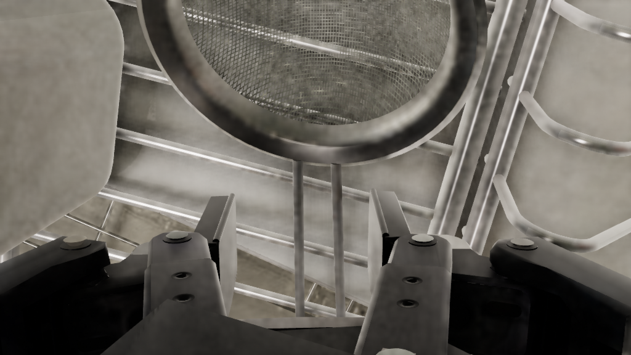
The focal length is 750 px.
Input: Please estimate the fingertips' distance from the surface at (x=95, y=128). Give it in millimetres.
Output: 62 mm
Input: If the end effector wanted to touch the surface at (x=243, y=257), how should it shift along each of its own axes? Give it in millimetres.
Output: left by 45 mm, then down by 110 mm, then forward by 277 mm
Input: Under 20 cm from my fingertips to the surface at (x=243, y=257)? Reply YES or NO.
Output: NO
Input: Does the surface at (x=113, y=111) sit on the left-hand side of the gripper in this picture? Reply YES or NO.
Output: YES
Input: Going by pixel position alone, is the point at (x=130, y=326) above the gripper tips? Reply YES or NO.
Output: NO
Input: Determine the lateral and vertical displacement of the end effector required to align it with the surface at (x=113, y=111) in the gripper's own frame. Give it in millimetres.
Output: left by 52 mm, then up by 30 mm
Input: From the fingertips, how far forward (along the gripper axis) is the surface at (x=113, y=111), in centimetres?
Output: 1.4 cm
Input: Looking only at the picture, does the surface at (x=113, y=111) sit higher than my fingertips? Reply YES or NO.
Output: YES
